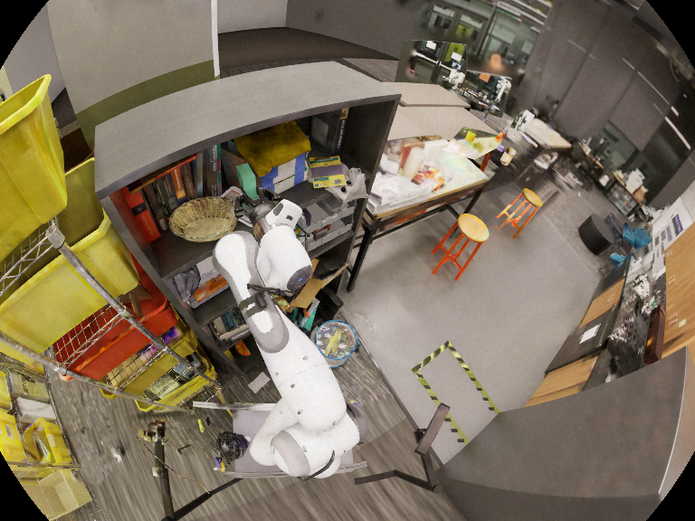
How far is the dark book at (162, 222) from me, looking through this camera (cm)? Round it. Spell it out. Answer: Seventy-two centimetres.
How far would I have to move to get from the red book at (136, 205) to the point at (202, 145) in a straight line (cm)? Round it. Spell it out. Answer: Thirty-two centimetres.
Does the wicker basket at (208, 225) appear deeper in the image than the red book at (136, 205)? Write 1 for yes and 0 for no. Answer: 1
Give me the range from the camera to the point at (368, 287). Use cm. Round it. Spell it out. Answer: Two hundred forty-nine centimetres.
